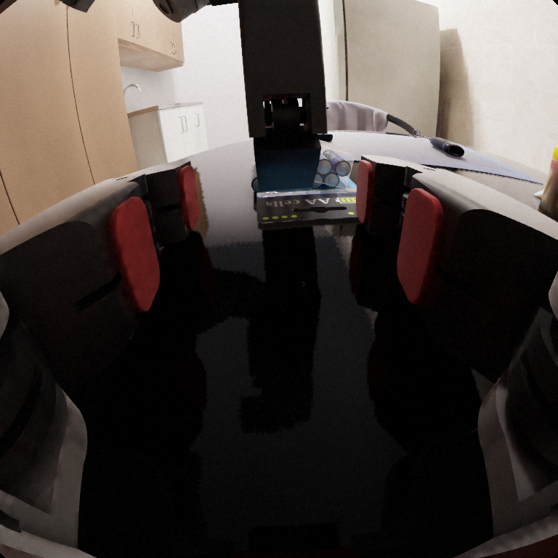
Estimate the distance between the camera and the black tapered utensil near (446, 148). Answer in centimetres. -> 36.3 cm
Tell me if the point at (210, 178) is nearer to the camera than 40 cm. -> Yes
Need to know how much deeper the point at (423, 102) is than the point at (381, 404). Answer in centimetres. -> 107.4 cm
